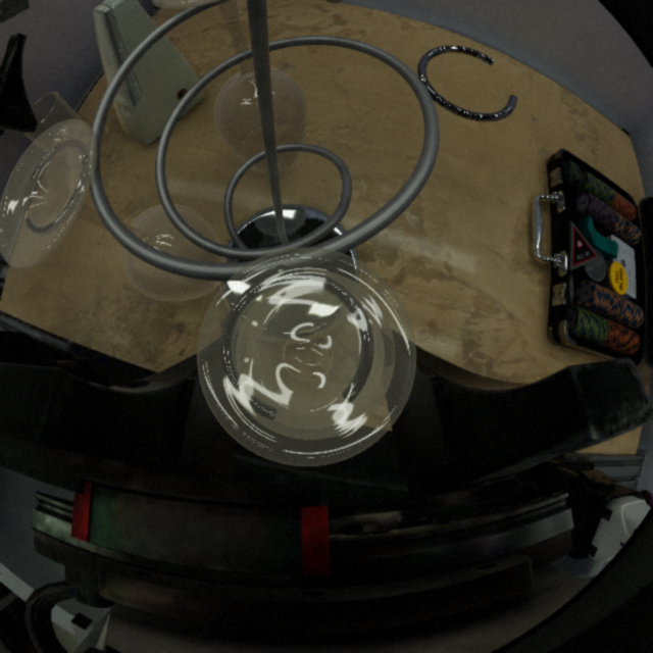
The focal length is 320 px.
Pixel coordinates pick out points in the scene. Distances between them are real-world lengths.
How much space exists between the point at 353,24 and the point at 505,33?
31.2 cm

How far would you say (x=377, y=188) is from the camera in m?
0.35

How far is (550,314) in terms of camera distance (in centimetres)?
34.1

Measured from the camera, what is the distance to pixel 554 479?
286 mm

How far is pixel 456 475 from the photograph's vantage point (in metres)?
0.07

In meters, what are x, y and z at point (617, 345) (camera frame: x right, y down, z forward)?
(0.410, 0.027, 0.314)

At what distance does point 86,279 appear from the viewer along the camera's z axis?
318mm

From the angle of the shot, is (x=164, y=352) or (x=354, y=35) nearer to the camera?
(x=164, y=352)

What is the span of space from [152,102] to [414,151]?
33.9cm

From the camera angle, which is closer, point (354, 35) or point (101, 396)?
point (101, 396)

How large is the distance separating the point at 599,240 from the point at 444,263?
10.67 inches

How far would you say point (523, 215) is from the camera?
0.36 meters

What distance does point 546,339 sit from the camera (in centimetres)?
34.5

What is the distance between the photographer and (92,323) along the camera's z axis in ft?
1.03

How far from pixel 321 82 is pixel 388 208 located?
0.41m

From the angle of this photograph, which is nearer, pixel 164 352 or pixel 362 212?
pixel 164 352

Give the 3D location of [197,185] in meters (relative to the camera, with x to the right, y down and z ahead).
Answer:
(-0.155, -0.170, 0.335)
